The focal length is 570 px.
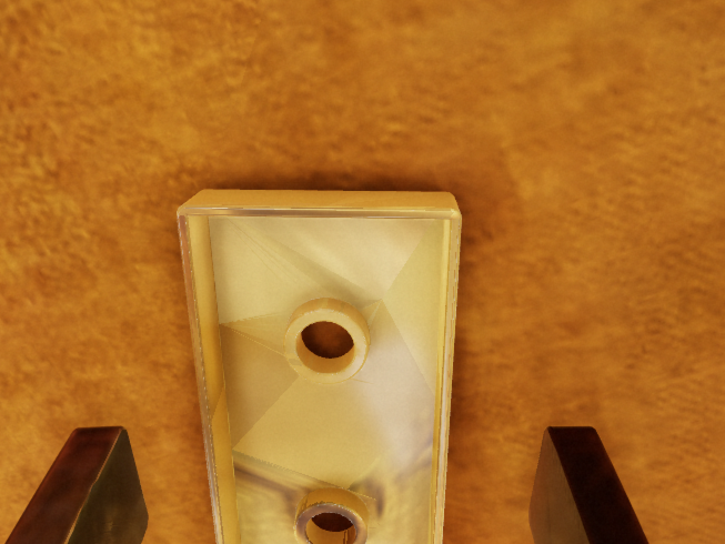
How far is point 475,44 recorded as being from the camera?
0.264 feet

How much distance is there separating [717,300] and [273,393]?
2.96 inches

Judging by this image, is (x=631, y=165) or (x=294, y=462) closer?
(x=631, y=165)

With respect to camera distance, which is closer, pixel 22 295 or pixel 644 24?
pixel 644 24

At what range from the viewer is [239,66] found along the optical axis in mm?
83

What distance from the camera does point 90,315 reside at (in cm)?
10.0

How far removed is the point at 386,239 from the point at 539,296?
0.089ft

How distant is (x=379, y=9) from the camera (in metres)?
0.08

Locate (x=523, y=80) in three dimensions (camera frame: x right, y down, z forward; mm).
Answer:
(23, -28, 82)

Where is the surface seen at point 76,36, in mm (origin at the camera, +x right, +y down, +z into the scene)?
(-41, -34, 83)

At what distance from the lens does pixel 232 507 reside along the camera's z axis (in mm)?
107

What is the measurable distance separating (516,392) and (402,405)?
20mm

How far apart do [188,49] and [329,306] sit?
4.3cm

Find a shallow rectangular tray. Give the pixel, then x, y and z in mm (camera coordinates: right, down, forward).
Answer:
(359, 404), at (-1, 23, 100)

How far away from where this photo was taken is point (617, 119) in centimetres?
8.3

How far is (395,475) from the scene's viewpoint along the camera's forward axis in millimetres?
106

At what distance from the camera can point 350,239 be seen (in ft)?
0.29
